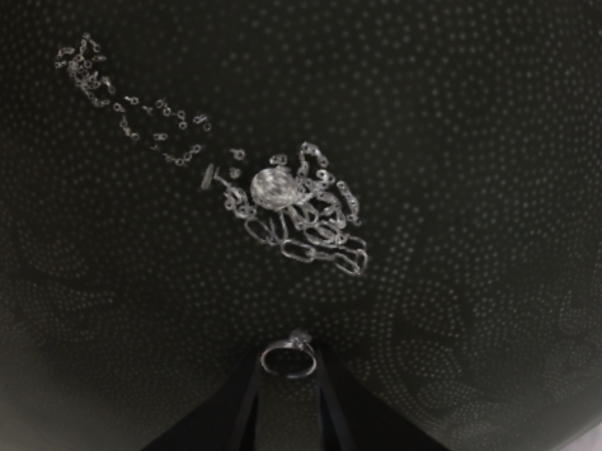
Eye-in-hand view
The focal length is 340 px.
Operator: Please tell me the depth of the surface at (x=60, y=281) as seen from the camera. (in centimeters)
Robot: 10 cm
Operator: Which is farther from the spot the photo was taken from, the surface at (x=266, y=94) or the surface at (x=100, y=308)?
Robot: The surface at (x=100, y=308)
Operator: Give the depth of the ring at (x=296, y=338) relative to the camera. (in centimeters)
Robot: 10 cm
Operator: Say whether the surface at (x=446, y=344) sits closer to the lens than the surface at (x=304, y=134) does. (yes/no)
Robot: No
Operator: How far does the camera sit from the surface at (x=114, y=75)? (in centimeters)
Robot: 7 cm
Operator: How much distance separates the camera from the surface at (x=222, y=409)? (in centimeters)
Robot: 7 cm
